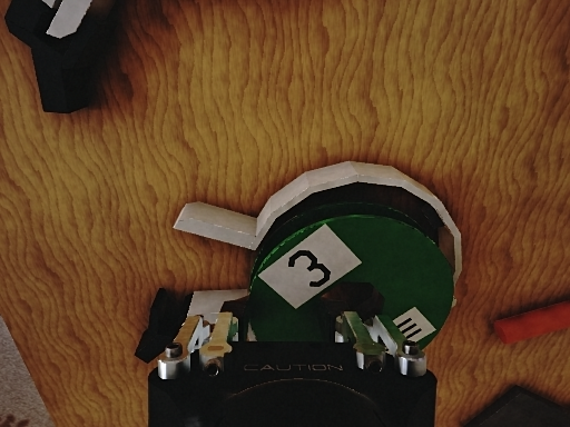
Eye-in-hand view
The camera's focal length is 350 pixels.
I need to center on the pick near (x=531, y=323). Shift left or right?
right

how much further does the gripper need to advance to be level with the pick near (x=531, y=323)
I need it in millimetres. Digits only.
25

